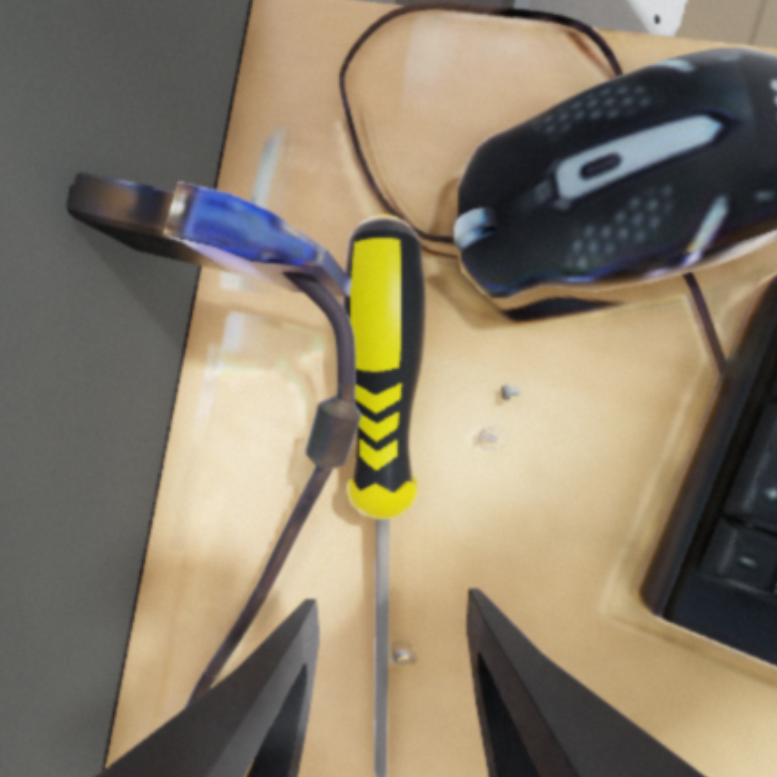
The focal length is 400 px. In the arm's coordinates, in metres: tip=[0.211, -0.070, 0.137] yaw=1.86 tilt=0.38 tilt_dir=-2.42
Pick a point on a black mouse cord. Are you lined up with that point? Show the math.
Black mouse cord: at (554, 17)
Spot straight below the gripper: (415, 553)
Offset right in the picture: about 0.055 m
Offset up in the picture: about 0.201 m
Picture right, in the arm's axes = (cos(yaw), sin(yaw)) = (cos(1.86), sin(1.86)) = (-0.285, 0.958)
Picture up, in the arm's axes = (-sin(yaw), cos(yaw)) = (-0.958, -0.285)
Move = offset right * picture right + offset up * picture up = 0.055 * (-0.285, 0.958) + 0.201 * (-0.958, -0.285) = (-0.208, -0.005) m
Target = tip + move = (0.211, -0.070) + (-0.208, -0.005) = (0.003, -0.075) m
Length of the move = sqrt((-0.208)^2 + (-0.005)^2) = 0.208 m
Lined up (within 0.02 m)? 0.208 >= 0.02, so no
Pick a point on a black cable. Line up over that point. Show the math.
Black cable: at (338, 434)
Spot straight below the gripper: (415, 553)
Offset right in the picture: about -0.018 m
Offset up in the picture: about 0.047 m
Picture right, in the arm's axes = (cos(yaw), sin(yaw)) = (cos(1.86), sin(1.86)) = (-0.285, 0.958)
Picture up, in the arm's axes = (-sin(yaw), cos(yaw)) = (-0.958, -0.285)
Move = offset right * picture right + offset up * picture up = -0.018 * (-0.285, 0.958) + 0.047 * (-0.958, -0.285) = (-0.040, -0.031) m
Target = tip + move = (0.211, -0.070) + (-0.040, -0.031) = (0.171, -0.101) m
Length of the move = sqrt((-0.040)^2 + (-0.031)^2) = 0.051 m
Already lined up (within 0.02 m)? 0.051 >= 0.02, so no
